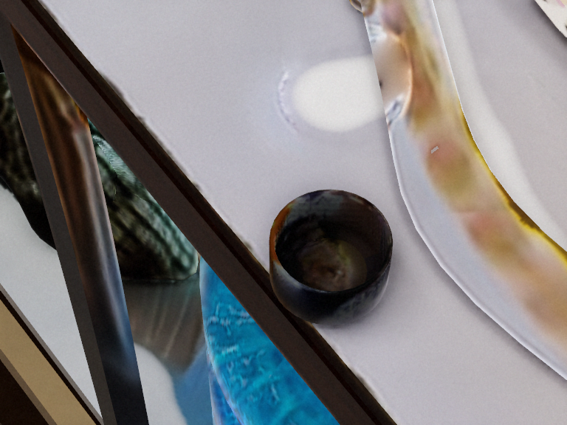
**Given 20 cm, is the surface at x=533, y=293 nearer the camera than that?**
no

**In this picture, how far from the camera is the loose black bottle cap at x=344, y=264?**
37.2 cm

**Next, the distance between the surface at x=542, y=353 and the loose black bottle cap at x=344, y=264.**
5.6 cm

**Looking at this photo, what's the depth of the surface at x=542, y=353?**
35.8 cm

